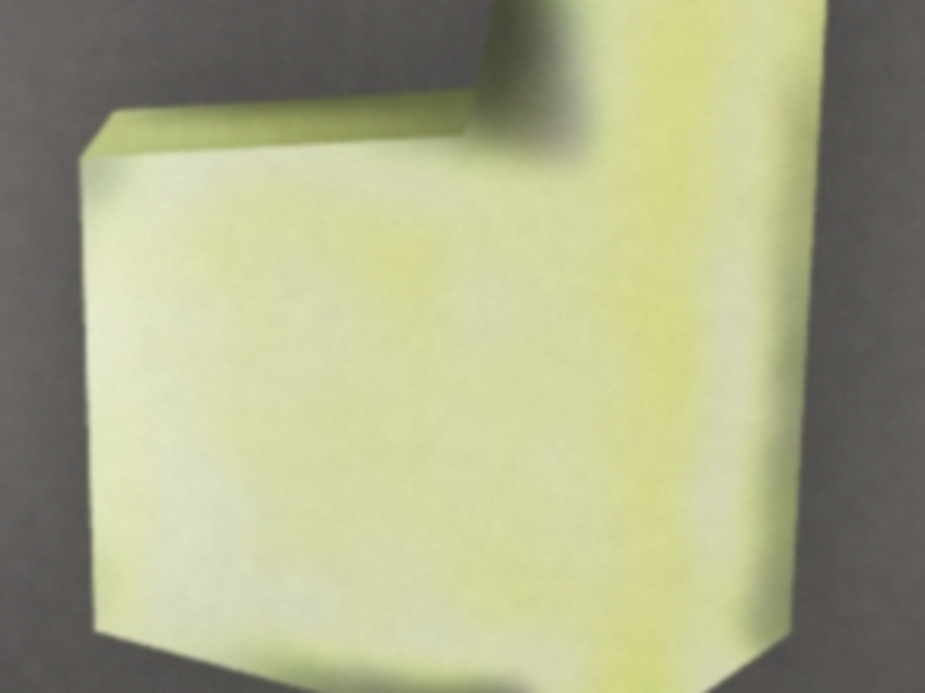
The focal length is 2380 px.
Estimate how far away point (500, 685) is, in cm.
8.2
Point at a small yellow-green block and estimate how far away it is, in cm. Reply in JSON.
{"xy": [605, 452], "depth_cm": 7.8}
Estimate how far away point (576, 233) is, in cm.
7.5
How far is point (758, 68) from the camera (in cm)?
7.2
